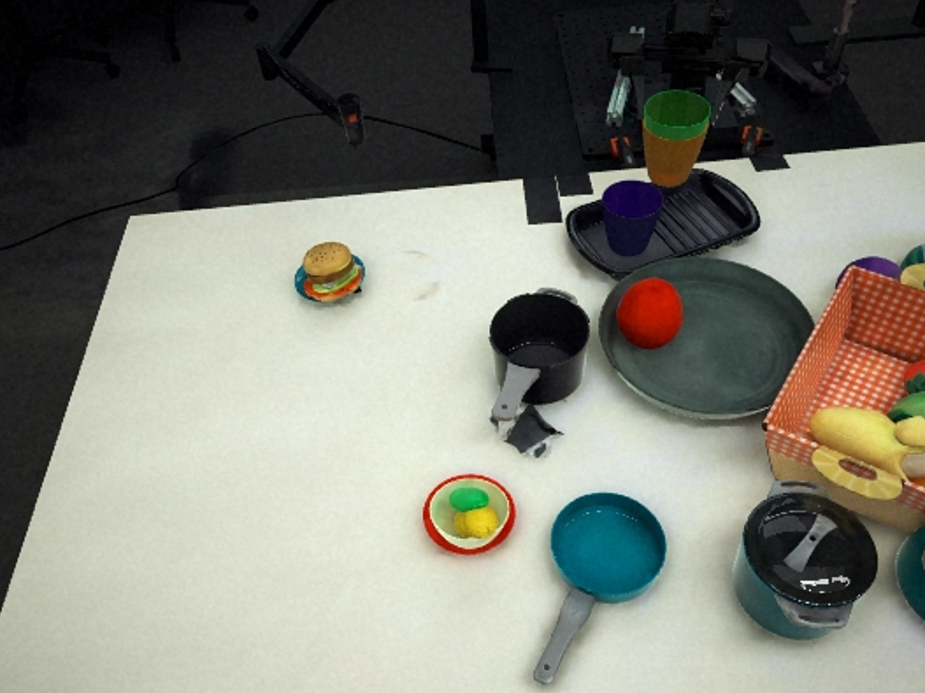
Q1. nearer the camera? the teal frying pan at [616, 532] or the orange cup at [664, 157]
Reply in plain English.
A1. Closer: the teal frying pan

Q2. What is the distance between the camera and the toy hamburger at [330, 278]? Reply in plain English.
A2. The camera is 42.6 inches from the toy hamburger at [330, 278].

Q3. Set the gripper width for the black pot at [555, 360]: how wide is it? Reply in plain English.
A3. I'd estimate 4.2 inches.

Q4. What's the grasp width for the toy hamburger at [330, 278]? Reply in plain English.
A4. About 3.0 inches across.

Q5. The toy hamburger at [330, 278] is how far from the teal frying pan at [616, 532]? Reply in plain English.
A5. It's about 18.9 inches.

